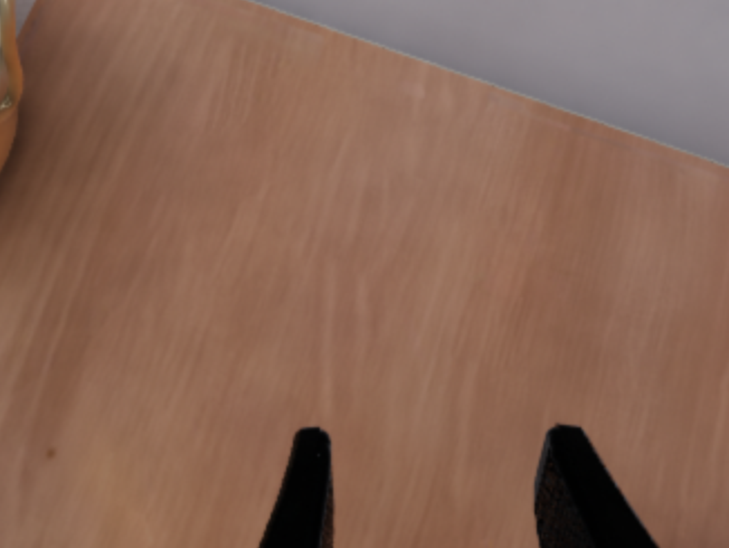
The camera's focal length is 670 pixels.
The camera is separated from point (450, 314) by 0.32 metres.
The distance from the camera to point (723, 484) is 0.32 metres.
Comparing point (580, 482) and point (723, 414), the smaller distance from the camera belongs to point (580, 482).
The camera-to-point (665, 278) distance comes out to 0.33 metres.
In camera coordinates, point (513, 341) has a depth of 0.32 metres.
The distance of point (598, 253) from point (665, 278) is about 0.03 metres.
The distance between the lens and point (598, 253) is 0.33 metres.
